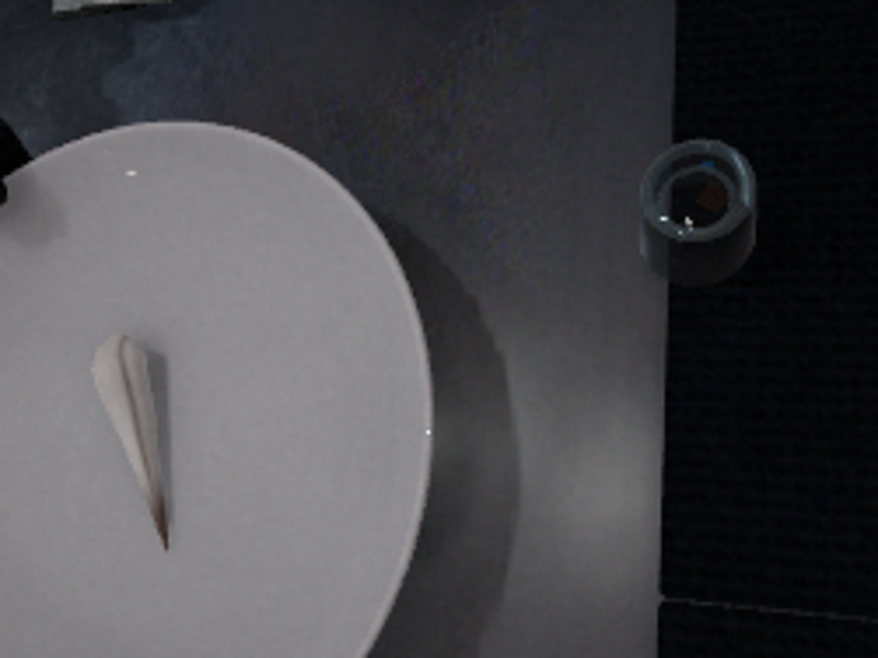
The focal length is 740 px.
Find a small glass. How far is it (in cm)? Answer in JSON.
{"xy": [694, 197], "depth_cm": 28.6}
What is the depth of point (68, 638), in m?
0.343
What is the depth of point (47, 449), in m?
0.377
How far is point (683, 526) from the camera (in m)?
0.298
